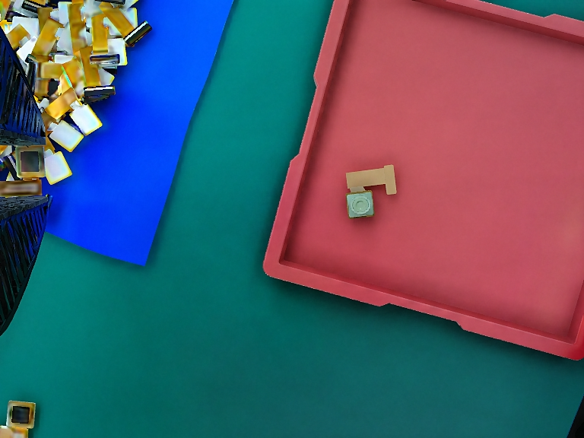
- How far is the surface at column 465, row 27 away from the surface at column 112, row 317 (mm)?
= 144
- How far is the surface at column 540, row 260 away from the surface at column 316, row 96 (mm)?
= 85
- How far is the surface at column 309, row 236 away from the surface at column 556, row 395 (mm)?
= 94
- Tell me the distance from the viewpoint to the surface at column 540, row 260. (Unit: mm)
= 213
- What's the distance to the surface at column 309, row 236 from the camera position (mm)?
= 216
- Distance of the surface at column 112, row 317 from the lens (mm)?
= 225
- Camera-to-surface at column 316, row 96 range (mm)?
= 209
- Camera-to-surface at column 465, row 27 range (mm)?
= 211
